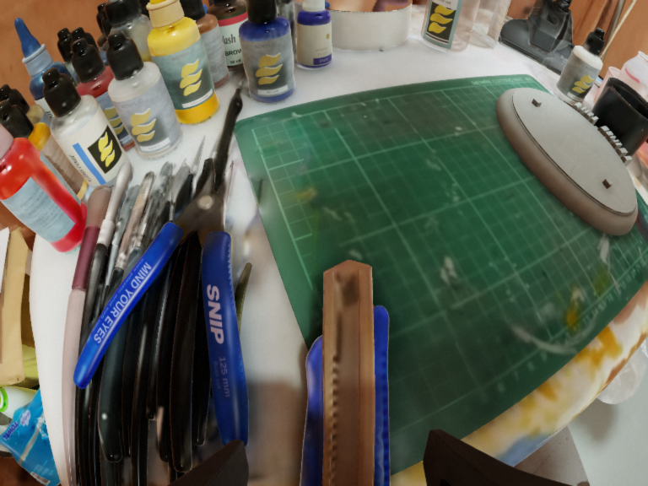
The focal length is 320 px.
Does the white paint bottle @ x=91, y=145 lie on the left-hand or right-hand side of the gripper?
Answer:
left
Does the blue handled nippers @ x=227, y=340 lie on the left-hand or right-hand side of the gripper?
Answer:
left
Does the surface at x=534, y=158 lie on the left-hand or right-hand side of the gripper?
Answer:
right
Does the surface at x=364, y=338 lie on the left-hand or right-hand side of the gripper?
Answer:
right
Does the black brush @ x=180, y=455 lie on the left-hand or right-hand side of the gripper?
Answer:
left
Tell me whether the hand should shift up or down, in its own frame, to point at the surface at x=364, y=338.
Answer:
up
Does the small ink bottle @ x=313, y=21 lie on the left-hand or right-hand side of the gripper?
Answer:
left
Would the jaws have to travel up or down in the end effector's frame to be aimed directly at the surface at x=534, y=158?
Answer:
up
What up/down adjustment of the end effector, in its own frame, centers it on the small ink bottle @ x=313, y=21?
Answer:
8.1 inches up
